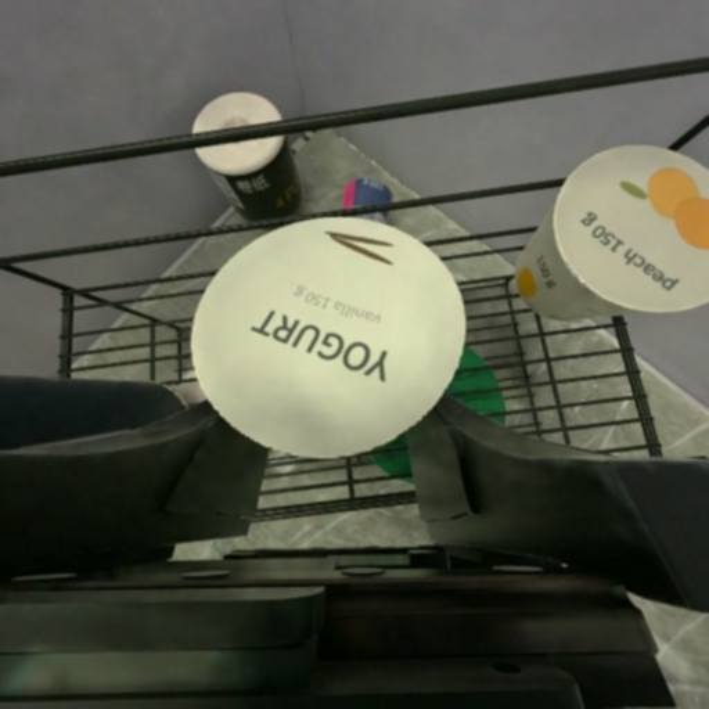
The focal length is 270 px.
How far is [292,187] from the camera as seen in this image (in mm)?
330

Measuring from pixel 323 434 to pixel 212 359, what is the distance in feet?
0.149

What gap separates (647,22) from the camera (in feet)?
0.510

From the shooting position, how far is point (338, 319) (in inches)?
3.70

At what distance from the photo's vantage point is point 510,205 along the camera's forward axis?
0.301 meters

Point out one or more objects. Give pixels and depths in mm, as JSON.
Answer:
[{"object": "black wire rack", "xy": [425, 107], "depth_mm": 107}, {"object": "white vanilla yogurt cup", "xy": [352, 348], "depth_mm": 89}]

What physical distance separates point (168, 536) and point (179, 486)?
11 mm

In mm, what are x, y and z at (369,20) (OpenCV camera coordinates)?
(14, -318, 256)

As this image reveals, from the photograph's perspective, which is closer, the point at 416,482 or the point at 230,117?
the point at 416,482

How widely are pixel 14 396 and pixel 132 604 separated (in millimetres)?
138

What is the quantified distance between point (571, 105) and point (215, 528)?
34.2 centimetres

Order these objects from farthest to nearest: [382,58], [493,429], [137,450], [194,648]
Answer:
1. [382,58]
2. [493,429]
3. [137,450]
4. [194,648]

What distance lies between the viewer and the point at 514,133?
24.4cm

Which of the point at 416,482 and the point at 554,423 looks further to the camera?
the point at 554,423

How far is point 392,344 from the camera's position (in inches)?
3.47

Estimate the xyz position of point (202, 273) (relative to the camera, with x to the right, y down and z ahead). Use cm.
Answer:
(-11.9, -6.4, 21.1)

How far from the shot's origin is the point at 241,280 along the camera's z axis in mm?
103

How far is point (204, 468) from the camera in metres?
0.074
